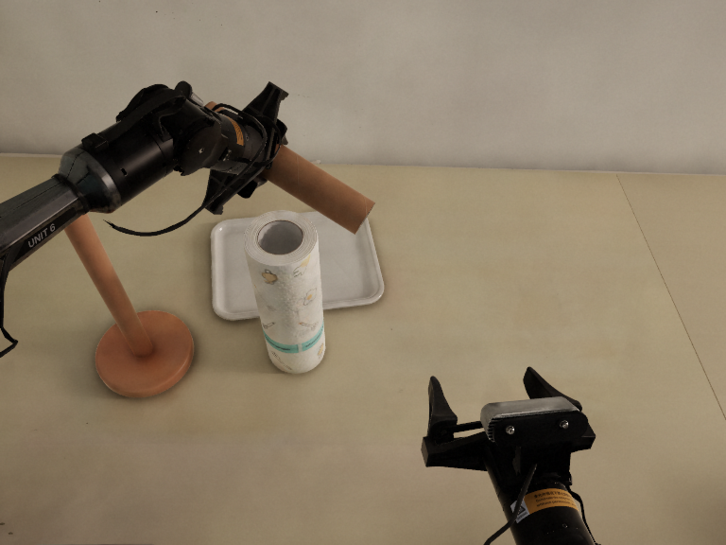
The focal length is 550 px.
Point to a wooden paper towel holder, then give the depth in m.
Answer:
(132, 342), 0.723 m

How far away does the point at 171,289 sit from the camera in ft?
2.804

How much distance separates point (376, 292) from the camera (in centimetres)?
85.5

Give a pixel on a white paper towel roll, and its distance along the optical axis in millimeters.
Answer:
(298,290), 627 millimeters

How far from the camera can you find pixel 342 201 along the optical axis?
27.51 inches

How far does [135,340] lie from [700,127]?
0.994 meters

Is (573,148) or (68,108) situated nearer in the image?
(68,108)

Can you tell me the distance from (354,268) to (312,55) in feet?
1.111

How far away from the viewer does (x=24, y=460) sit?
69.1cm

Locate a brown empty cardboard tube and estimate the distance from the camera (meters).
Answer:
[289,177], 0.698 meters

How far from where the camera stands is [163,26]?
822 millimetres

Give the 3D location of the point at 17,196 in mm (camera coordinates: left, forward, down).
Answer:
(258, 414, -57)

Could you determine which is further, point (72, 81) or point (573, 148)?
point (573, 148)

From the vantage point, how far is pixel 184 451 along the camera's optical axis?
70.7 centimetres

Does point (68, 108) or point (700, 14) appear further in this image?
point (68, 108)

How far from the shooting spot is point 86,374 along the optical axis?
2.506 ft

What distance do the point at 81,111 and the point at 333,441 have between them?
0.693 metres

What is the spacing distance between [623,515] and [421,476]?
254 mm

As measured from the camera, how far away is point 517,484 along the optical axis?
1.510 feet

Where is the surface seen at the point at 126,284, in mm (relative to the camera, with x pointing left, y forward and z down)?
(365, 856, 18)
